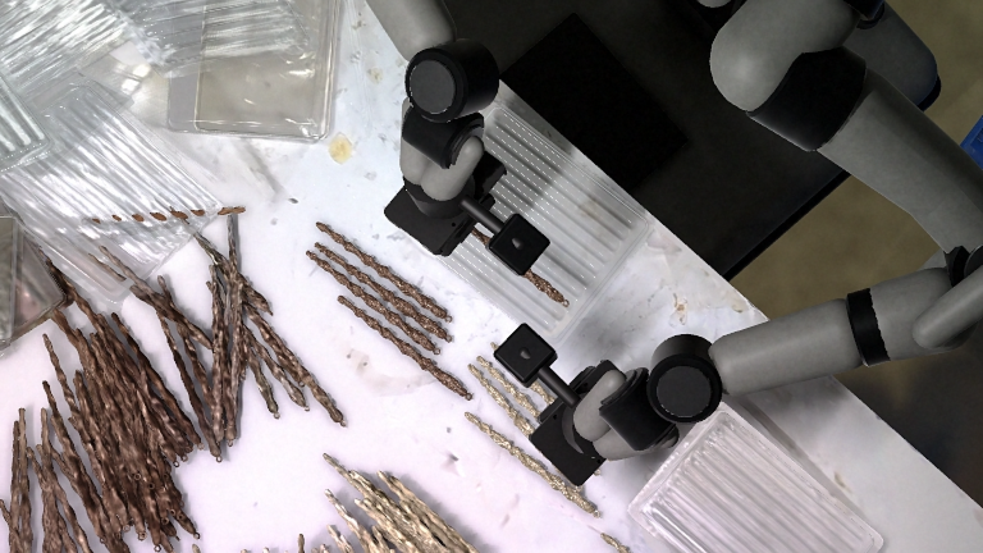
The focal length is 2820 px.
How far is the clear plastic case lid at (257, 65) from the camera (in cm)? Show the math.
Actual span ≈ 13.0 cm
Opposite edges: (194, 64), (331, 68)
Span in the image = √((331 − 194)² + (68 − 64)²) = 137 px
Depth = focal length × actual span / span in the image = 2820 × 13.0 / 137 = 267.6 cm
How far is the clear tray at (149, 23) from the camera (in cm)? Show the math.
Actual span ≈ 16.6 cm
Opposite edges: (129, 39), (303, 39)
Span in the image = 303 − 129 = 174 px
Depth = focal length × actual span / span in the image = 2820 × 16.6 / 174 = 269.0 cm
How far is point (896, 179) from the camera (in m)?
2.262
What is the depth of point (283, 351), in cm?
265.0
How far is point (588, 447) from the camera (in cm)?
248.5
